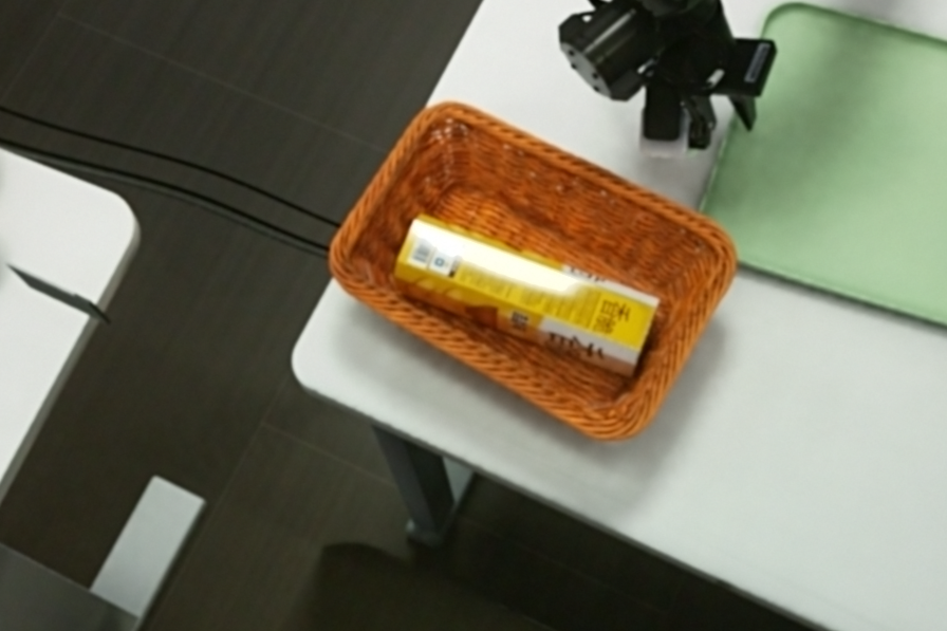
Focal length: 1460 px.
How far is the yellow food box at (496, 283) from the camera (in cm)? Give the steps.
Real span ~ 20.9 cm
Endpoints: (402, 249), (645, 338)
Span in pixels = sqrt((645 - 402)**2 + (338 - 249)**2) = 259 px
Depth = focal length * real span / span in pixels = 1460 * 20.9 / 259 = 117.8 cm
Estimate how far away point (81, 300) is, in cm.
98.4
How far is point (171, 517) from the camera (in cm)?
193.2
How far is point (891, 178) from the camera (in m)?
1.268
